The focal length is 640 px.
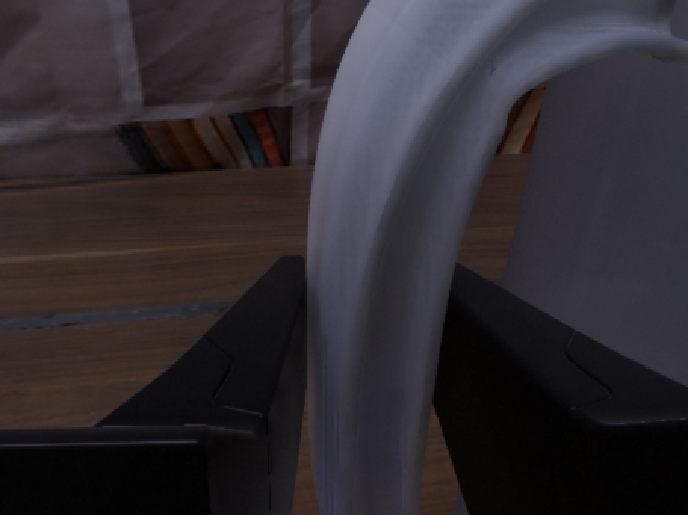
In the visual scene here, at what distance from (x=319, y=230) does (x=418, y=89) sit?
1.14 inches

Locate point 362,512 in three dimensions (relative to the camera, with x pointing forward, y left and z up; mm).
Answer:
(121, -3, -48)

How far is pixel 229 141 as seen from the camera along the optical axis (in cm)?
69.7

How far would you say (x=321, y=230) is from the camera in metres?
0.089

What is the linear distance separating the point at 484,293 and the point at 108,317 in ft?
1.419

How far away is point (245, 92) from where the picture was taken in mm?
659

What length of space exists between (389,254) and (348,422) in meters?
0.024

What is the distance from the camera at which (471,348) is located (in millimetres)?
84

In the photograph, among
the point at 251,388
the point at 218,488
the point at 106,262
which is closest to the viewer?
the point at 218,488

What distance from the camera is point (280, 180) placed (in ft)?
2.278

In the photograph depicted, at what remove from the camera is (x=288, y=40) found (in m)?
0.645

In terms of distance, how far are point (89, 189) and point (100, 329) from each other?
258mm

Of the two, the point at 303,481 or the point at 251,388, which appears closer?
the point at 251,388

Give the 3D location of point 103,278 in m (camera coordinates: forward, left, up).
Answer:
(0.520, 0.199, -0.018)

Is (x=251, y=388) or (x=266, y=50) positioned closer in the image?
(x=251, y=388)

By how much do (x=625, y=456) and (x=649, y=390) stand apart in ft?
0.045

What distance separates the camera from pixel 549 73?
7.4 cm

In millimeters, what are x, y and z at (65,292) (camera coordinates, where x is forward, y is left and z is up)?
(501, 223, -28)

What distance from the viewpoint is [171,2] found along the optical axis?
0.593 metres

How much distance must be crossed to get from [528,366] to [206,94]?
62.6cm

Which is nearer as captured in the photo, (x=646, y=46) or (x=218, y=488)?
(x=218, y=488)

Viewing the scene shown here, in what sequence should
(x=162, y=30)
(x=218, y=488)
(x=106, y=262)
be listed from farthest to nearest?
1. (x=162, y=30)
2. (x=106, y=262)
3. (x=218, y=488)

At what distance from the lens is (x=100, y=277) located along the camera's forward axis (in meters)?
0.522
